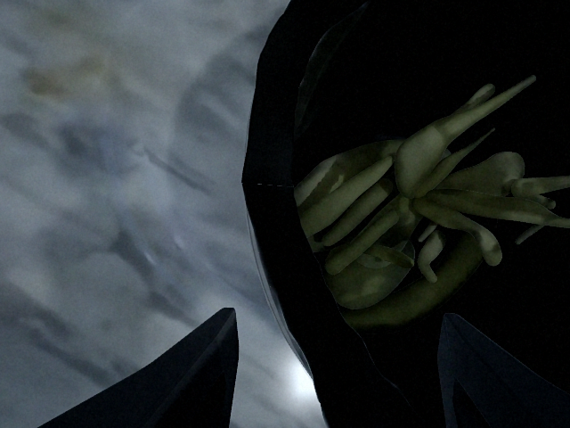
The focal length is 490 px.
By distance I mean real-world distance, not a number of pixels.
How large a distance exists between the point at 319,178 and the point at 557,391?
1.045 feet

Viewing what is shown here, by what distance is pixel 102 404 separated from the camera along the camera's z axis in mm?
68

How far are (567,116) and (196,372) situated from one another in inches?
12.94

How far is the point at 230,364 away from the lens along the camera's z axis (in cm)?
10.8

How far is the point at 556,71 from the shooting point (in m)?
0.303

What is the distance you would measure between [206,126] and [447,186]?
21.2 centimetres

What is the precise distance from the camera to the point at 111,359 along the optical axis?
38.4 centimetres

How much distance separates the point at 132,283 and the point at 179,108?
151mm

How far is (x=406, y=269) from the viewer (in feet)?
1.246

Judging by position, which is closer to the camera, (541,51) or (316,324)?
(316,324)

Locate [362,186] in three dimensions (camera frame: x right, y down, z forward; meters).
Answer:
(0.052, -0.018, 0.329)

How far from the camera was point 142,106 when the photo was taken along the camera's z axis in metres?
0.415

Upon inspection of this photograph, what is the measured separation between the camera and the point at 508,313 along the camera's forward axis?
1.263 feet

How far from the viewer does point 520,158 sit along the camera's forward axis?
0.927ft

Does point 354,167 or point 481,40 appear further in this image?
point 354,167

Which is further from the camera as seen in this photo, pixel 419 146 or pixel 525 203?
pixel 419 146

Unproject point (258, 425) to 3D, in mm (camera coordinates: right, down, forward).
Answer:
(-21, 170, 391)
